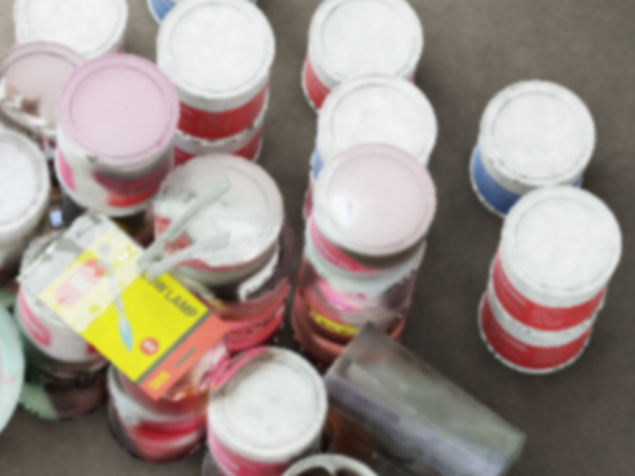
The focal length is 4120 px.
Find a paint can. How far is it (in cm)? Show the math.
Location: (529, 281)
Edges: (531, 332), (579, 189)
Apparent size = √((579 - 531)² + (332 - 189)²) = 151 px
Real size ≈ 14.8 cm
Distance = focal length × real size / apparent size = 4120 × 14.8 / 151 = 403.8 cm
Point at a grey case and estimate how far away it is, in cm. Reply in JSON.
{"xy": [483, 451], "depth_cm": 374.7}
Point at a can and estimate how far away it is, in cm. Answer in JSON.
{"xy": [6, 204], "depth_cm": 380.1}
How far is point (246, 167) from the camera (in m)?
3.764
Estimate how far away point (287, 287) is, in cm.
389.6
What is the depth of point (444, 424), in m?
3.749
